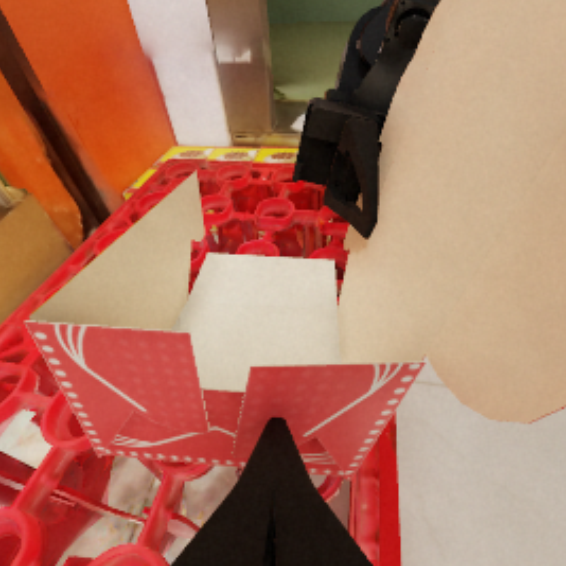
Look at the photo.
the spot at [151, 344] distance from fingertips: 0.047 meters
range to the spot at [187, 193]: 0.218 meters
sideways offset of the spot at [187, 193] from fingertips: left by 0.063 meters
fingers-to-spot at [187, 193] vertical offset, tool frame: up by 0.061 meters
